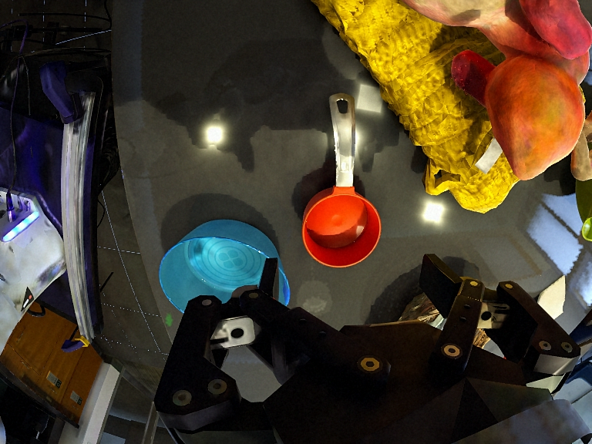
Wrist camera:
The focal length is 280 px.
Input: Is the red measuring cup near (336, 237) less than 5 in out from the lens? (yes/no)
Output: no
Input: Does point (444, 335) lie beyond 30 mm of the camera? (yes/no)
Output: yes
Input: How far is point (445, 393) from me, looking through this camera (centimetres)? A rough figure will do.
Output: roughly 4 cm
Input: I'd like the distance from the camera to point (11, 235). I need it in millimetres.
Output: roughly 247 mm
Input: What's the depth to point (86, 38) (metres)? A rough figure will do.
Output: roughly 0.81 m
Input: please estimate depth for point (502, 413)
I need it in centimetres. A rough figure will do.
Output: roughly 3 cm
